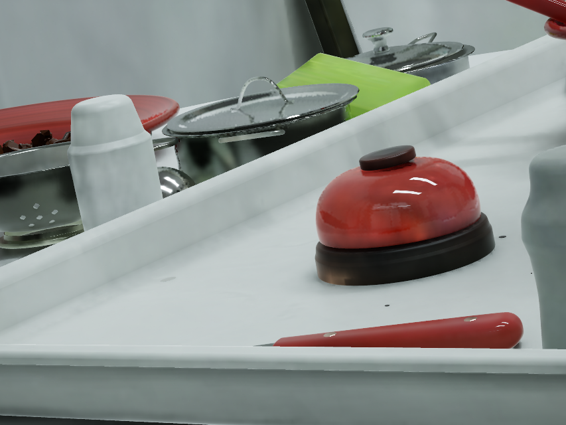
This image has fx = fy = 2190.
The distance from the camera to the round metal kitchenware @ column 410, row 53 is 1258 millimetres.
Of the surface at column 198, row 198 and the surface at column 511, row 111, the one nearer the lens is the surface at column 198, row 198.
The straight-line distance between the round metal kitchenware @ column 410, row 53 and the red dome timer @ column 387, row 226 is 430 millimetres.
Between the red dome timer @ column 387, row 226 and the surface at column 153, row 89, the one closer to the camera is the red dome timer @ column 387, row 226.
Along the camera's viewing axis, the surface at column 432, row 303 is 801 millimetres out.
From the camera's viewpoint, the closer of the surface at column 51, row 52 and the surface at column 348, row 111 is the surface at column 348, row 111.
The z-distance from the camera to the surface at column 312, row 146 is 1033 millimetres.
